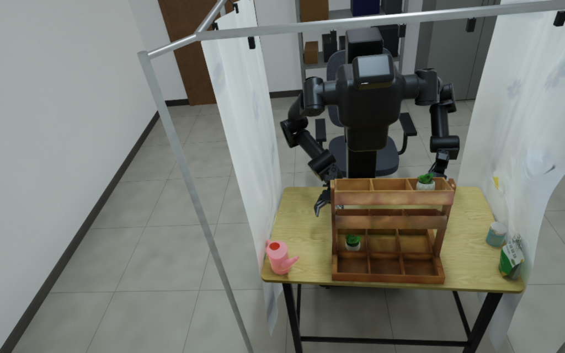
### quick q: the pink watering can @ (x=280, y=262) under 2.5 ft from the cam?
No

### checking depth order, the brown wooden divider rack @ (x=412, y=240) or the spot at (x=419, y=352) nearer the camera?
brown wooden divider rack @ (x=412, y=240)

### Is the spot at (x=207, y=271) in excess of 17 ft from the lens?
No

### farther from camera: the spot at (x=219, y=266) or the blue tin @ (x=497, y=241)?
blue tin @ (x=497, y=241)

### Camera distance of the spot at (x=390, y=347), in feet? Just the number.
6.5

### The spot at (x=249, y=292) farther than the spot at (x=360, y=33) by, in feet? Just the number.
2.4

### How far apart, point to point, are the blue tin @ (x=497, y=241) and the spot at (x=219, y=266), in feet? Just the number.
3.7

